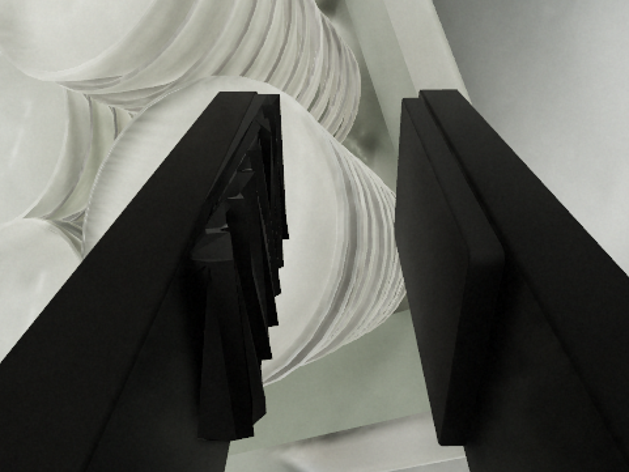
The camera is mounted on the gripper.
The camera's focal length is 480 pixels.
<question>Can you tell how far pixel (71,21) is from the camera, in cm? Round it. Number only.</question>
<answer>15</answer>
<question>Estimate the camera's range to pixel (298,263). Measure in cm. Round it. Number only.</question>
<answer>12</answer>
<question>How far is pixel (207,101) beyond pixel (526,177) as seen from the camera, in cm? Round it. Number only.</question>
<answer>7</answer>
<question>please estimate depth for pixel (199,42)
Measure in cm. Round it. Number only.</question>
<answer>13</answer>
